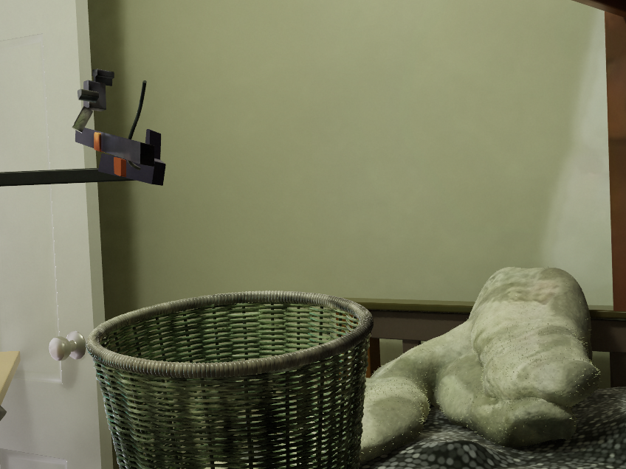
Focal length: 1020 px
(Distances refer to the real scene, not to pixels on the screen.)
Going straight from point x=422, y=164 to point x=281, y=262 covers 1.4 ft.
From point x=183, y=91 to point x=222, y=150 it is 0.6 ft.
Of point x=183, y=91 and point x=493, y=223, the lower depth value goes to point x=493, y=223.
The estimated depth of point x=281, y=262 from the camera is 7.5 ft.
A string stretched from point x=455, y=98 to point x=493, y=223 would measure 0.8 ft.
Point x=455, y=98 appears at a camera distance of 6.6 ft.
The distance from the camera to point x=423, y=246 is 6.8 ft.
The distance from the camera to point x=222, y=150 comes out to 7.7 ft.
